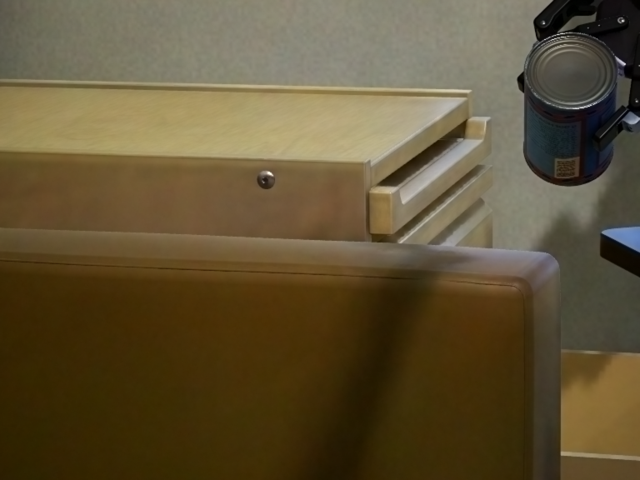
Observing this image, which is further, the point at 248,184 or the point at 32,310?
the point at 248,184

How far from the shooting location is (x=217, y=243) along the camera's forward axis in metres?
1.750

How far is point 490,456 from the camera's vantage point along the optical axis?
5.429 ft

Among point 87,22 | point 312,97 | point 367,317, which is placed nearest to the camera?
point 367,317

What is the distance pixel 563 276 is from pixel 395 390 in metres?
0.688

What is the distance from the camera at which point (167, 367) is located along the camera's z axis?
171.6 centimetres

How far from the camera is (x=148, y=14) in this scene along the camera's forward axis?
7.897 ft

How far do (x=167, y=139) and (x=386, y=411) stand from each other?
42.8 cm

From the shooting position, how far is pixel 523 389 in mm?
1644

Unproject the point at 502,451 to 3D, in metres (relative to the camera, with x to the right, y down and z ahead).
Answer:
(0.125, 0.145, 1.652)

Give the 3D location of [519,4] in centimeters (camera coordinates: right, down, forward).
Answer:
(19.0, -22.4, 228.6)

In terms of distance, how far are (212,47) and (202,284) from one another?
0.734 metres

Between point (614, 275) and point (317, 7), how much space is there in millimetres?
389

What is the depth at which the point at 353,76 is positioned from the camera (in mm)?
2352

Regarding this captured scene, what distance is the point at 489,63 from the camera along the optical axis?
2.306 metres

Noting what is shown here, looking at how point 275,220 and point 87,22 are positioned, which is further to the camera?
point 87,22

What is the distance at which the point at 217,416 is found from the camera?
1711mm
